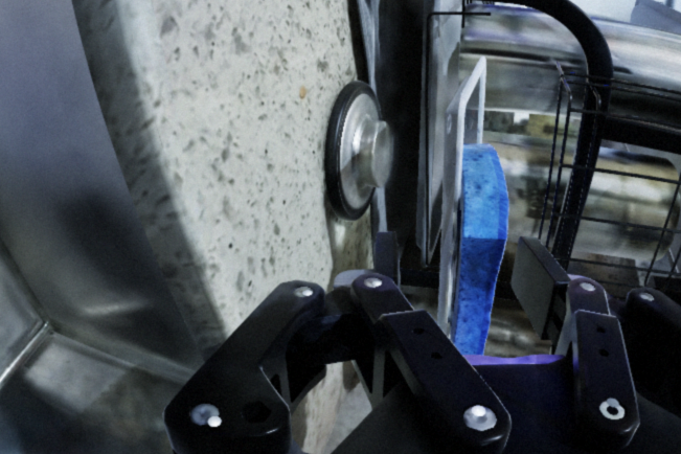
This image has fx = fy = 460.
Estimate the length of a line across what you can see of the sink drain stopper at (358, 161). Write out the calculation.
Actual size ~ 8.3 cm
Edges: (358, 80), (358, 219)
Apparent size = 219 - 80 = 139 px
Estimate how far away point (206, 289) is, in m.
0.152
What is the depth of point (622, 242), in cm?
31.1
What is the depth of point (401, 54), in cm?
35.1
